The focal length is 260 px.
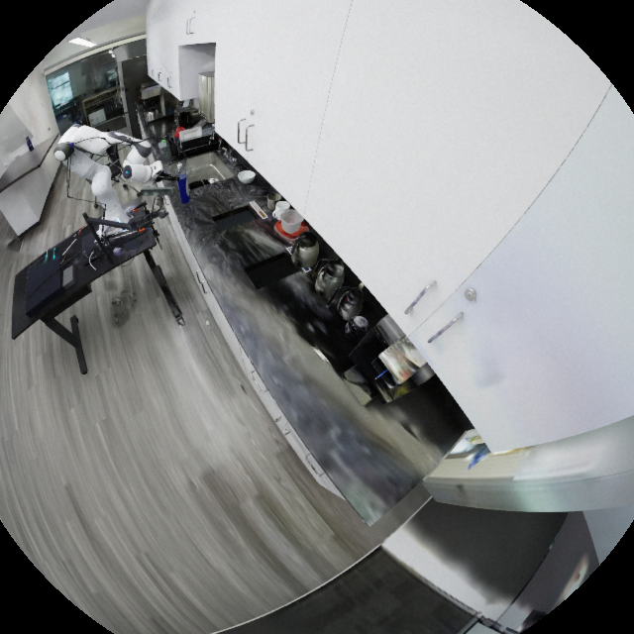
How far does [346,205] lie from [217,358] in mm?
1588

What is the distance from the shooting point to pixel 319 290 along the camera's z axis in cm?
115.5

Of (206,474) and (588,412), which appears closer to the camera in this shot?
(588,412)

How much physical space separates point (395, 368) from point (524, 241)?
516 millimetres

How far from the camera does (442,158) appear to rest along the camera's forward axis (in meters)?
0.327

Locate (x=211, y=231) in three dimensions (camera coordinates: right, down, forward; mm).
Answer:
(-568, -461, 1266)

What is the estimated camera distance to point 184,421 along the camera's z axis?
154.2 cm

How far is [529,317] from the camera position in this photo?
0.317 m

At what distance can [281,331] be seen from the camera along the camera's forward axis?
105.8 cm

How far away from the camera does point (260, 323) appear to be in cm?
105.8

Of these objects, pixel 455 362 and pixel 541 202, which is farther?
pixel 455 362

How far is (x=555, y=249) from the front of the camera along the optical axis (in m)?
0.241

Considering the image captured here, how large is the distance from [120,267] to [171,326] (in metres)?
0.970

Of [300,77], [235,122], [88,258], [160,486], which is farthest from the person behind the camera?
[160,486]

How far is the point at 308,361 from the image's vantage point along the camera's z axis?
1015mm

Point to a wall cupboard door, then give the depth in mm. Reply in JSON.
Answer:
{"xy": [280, 113], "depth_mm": 577}

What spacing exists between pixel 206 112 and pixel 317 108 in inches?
58.44

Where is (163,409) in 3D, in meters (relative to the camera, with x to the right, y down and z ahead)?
(-1.090, 0.659, 1.545)
